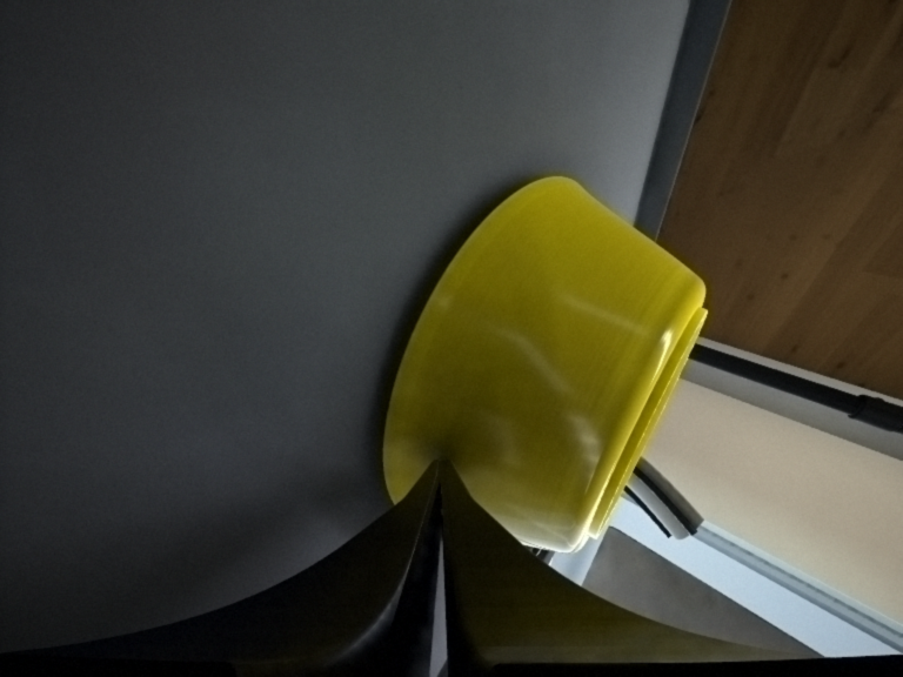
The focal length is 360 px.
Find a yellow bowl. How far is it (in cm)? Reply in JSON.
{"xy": [480, 374], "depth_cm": 11.1}
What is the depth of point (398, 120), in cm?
8.7
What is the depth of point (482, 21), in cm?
9.8
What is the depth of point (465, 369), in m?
0.111
